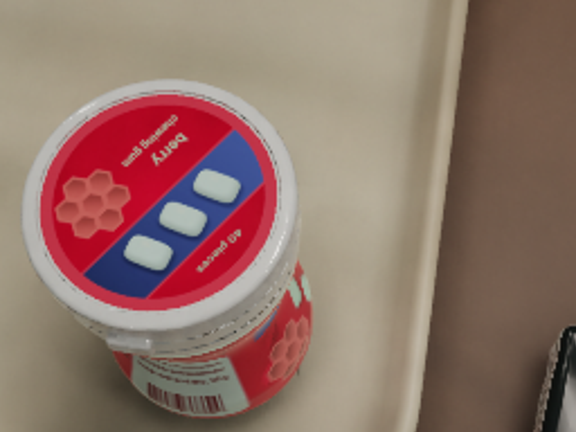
Operator: I'm wondering how far pixel 131,133 is from the red gum bottle @ 264,361.
Robot: 3 in
Operator: The red gum bottle @ 264,361 is how far from the camera?
Robot: 10 in
Operator: Can you tell if pixel 390,136 is closer to the camera than pixel 219,194?
Robot: No
Operator: Is it pixel 527,5 or pixel 131,133 that's closer to the camera?
Robot: Pixel 131,133
Operator: Range to pixel 302,84?
Robot: 12 in
Operator: What's the z-distance of pixel 345,322 from the camera?
Robot: 11 in
Operator: For this image, determine the depth of pixel 523,394.
Robot: 11 in
